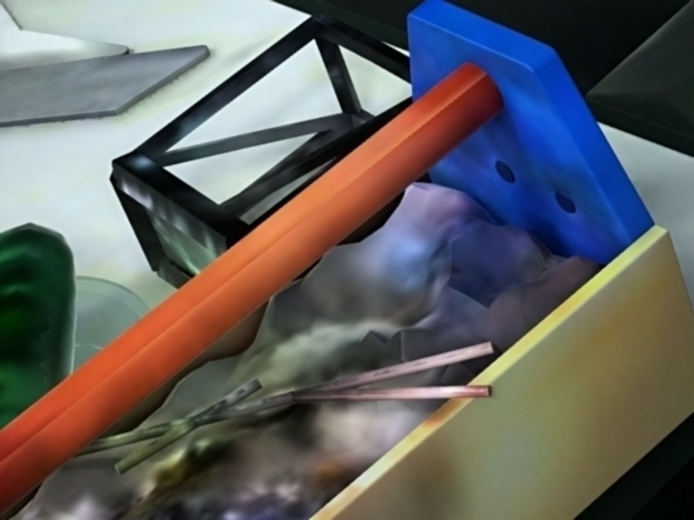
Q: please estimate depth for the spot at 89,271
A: Estimated at 100.7 cm.
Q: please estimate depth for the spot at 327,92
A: Estimated at 104.6 cm.
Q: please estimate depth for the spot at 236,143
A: Estimated at 98.1 cm.
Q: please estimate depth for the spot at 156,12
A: Estimated at 112.9 cm.
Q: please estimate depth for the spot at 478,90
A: Estimated at 81.2 cm.
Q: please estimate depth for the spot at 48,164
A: Estimated at 106.8 cm.
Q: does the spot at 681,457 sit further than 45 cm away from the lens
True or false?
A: true
